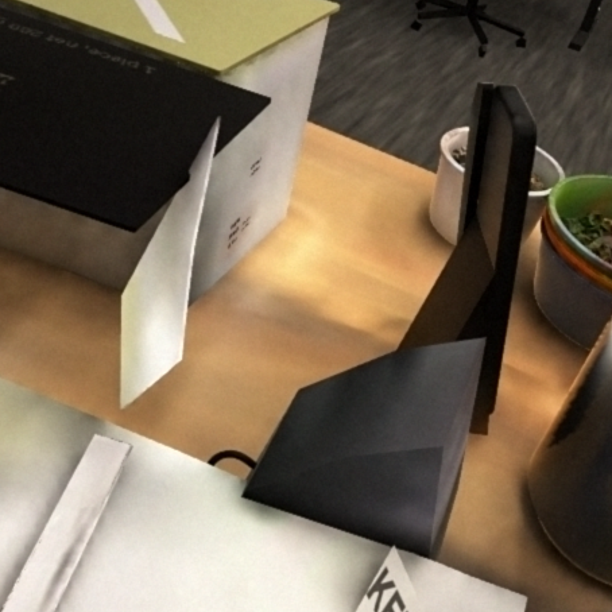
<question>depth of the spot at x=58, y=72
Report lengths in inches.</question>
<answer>12.4 inches</answer>
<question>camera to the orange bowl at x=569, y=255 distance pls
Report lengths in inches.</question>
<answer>17.8 inches</answer>
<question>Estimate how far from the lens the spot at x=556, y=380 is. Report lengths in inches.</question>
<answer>17.8 inches</answer>
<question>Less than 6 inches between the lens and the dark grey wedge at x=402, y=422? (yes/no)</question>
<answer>no</answer>
